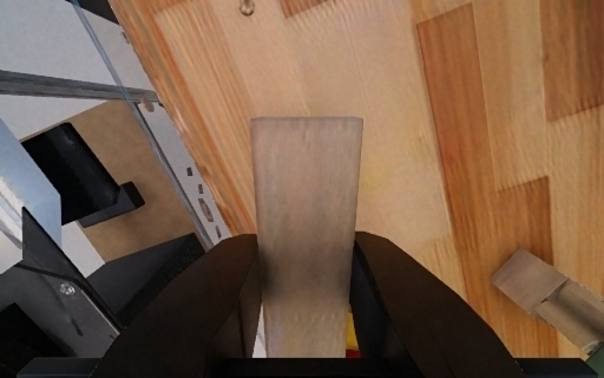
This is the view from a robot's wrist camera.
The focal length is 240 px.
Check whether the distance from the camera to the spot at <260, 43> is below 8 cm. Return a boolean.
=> False
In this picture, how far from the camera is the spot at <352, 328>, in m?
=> About 0.16 m
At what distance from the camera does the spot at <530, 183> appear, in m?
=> About 0.14 m
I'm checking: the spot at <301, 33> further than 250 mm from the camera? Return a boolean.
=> False
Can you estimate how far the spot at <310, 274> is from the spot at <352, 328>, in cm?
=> About 12 cm
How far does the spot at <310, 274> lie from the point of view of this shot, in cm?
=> About 7 cm
